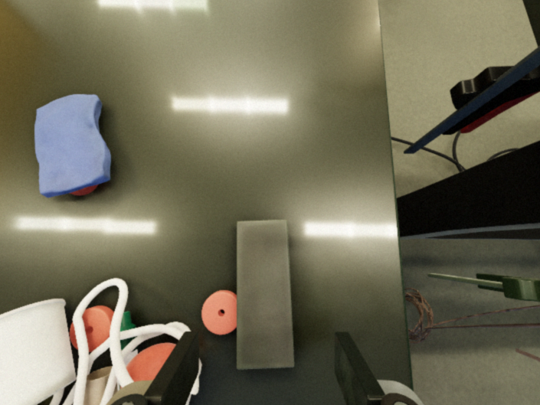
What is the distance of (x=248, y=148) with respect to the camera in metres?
0.246

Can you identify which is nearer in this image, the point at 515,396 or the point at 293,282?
the point at 293,282

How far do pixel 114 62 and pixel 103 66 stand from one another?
14mm

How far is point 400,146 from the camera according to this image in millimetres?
1044

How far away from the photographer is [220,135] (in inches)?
9.81

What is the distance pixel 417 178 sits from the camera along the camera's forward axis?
100.9 cm

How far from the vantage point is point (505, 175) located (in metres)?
0.338

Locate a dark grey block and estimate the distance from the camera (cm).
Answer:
[258,254], 19.5 cm

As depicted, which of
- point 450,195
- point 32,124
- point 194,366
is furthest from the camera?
point 450,195

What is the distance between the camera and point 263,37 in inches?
11.00

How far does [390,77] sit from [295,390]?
137.0 cm

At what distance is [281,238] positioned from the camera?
198mm

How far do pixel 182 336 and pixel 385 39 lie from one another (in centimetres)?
157.3

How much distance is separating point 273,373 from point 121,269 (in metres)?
0.175

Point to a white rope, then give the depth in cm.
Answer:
[77, 320], 18.6 cm

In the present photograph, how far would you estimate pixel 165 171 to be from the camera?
0.239m

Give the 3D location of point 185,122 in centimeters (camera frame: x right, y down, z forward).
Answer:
(-9.6, -9.2, 25.3)

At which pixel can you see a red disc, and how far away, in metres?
(224, 301), 0.200 metres

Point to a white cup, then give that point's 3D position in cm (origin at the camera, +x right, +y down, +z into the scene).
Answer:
(26, 370), at (-17.1, 11.9, 15.3)

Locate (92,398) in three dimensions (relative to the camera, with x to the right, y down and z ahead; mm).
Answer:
(-141, 155, 172)

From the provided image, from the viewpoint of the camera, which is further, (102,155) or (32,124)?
(32,124)
